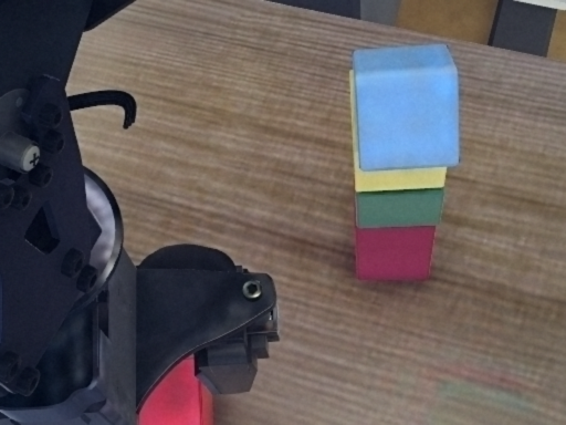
(1) I want the one farther from the camera, point [454, 92] or the green block at [383, 204].
Solution: The green block at [383, 204]
(2) Tell me if point [263, 369] is farther away than point [17, 131]. Yes or no?
Solution: Yes
(3) Estimate how far from the lens point [482, 306] is.
Solution: Approx. 415 millimeters
